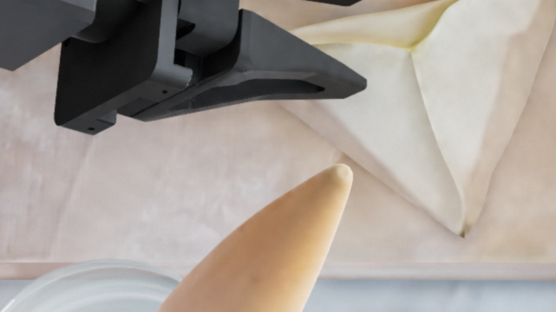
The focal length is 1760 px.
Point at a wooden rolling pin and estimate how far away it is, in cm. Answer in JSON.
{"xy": [289, 261], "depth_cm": 33.9}
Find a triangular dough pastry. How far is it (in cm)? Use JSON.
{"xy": [468, 87], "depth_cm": 63.7}
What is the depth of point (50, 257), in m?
0.630
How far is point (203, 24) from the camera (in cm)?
55.2
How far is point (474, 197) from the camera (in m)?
0.625
